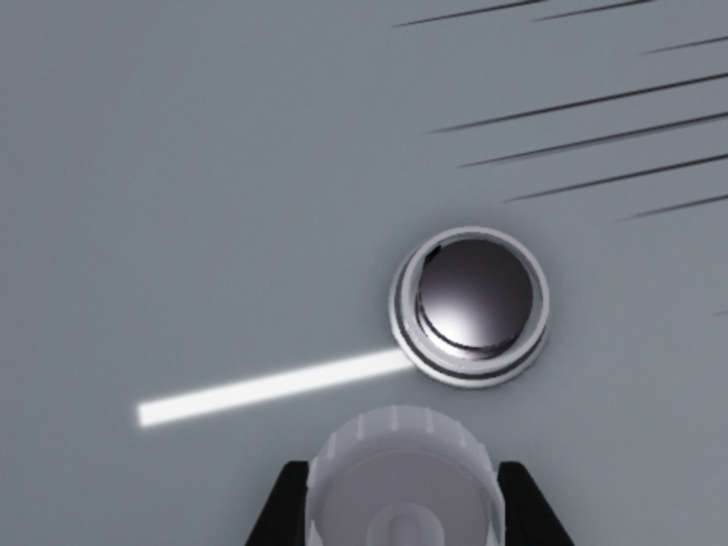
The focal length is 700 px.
the coin battery @ (489, 310) camera distance:
12.0 cm
the surface at (592, 144) compared to the surface at (578, 528), nearer:
the surface at (578, 528)
line length the surface at (166, 345) to the coin battery @ (489, 310):
5.8 cm
measured depth of the surface at (166, 345):
12.8 cm
Euclidean the surface at (405, 385)–the surface at (578, 528):
3.8 cm
